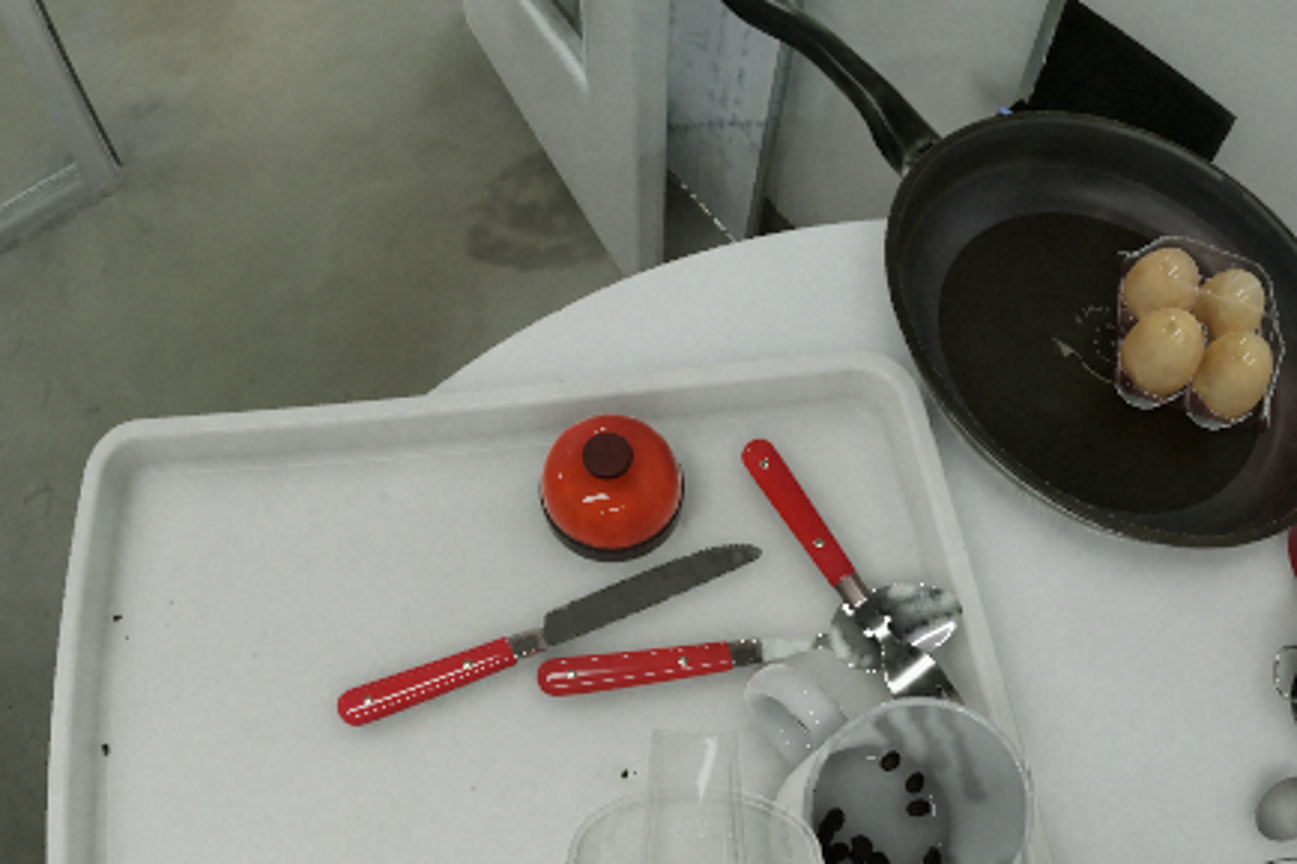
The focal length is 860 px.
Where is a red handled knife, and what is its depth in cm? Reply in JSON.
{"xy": [476, 668], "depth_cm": 35.4}
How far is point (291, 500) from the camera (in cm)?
40.3
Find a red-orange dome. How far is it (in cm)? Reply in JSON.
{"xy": [587, 497], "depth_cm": 37.7}
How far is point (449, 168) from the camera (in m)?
1.58
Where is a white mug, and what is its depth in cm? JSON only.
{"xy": [847, 757], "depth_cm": 34.2}
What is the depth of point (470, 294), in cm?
140.5
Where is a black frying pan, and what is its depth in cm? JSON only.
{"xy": [999, 324], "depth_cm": 49.5}
